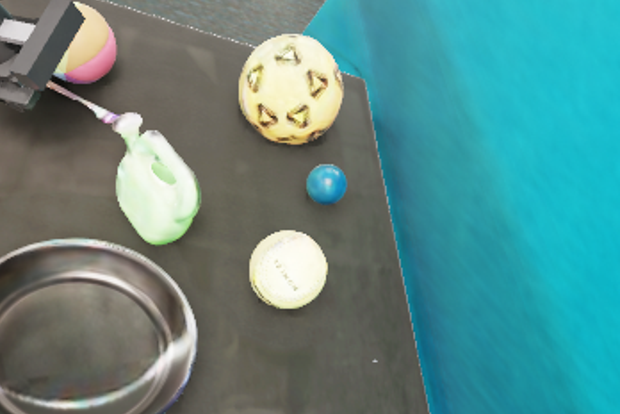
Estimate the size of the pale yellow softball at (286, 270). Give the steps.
Physical span ≈ 9.2 cm
Endpoints: (260, 297), (315, 242)
Span in pixels = √((315 − 260)² + (297 − 242)²) = 78 px
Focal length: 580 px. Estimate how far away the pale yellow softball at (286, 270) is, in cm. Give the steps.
Distance = focal length × physical span / span in pixels = 580 × 9.2 / 78 = 68.4 cm
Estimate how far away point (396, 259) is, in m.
0.85
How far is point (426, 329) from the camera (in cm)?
78.0
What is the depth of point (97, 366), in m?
0.60
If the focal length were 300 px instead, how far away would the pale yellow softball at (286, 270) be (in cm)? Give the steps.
Distance = focal length × physical span / span in pixels = 300 × 9.2 / 78 = 35.4 cm
